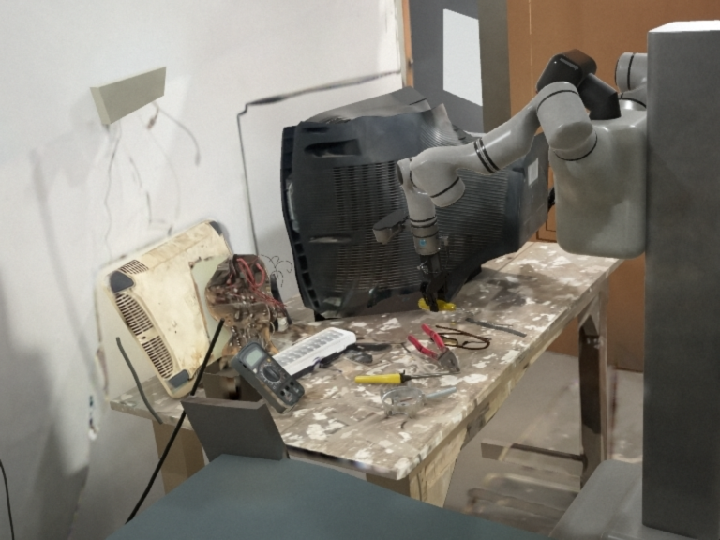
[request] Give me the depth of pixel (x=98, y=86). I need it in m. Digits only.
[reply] 1.79
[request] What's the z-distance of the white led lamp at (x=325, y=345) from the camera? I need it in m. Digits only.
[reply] 2.00
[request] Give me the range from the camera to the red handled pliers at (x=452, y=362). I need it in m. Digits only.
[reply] 1.90
